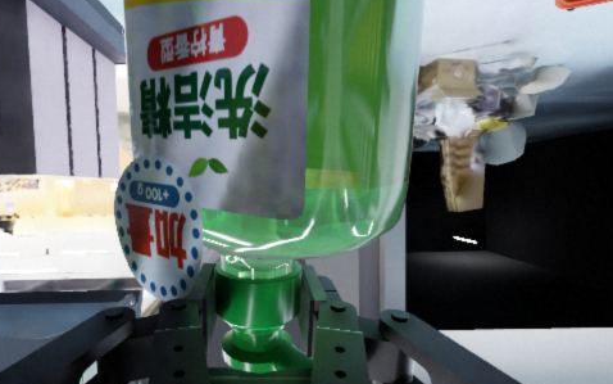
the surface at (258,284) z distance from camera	125 millimeters
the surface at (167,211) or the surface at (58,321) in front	the surface at (167,211)
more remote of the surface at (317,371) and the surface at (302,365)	the surface at (302,365)
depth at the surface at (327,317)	107 millimeters
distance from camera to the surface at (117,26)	392 millimeters
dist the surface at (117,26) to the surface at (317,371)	451 millimeters
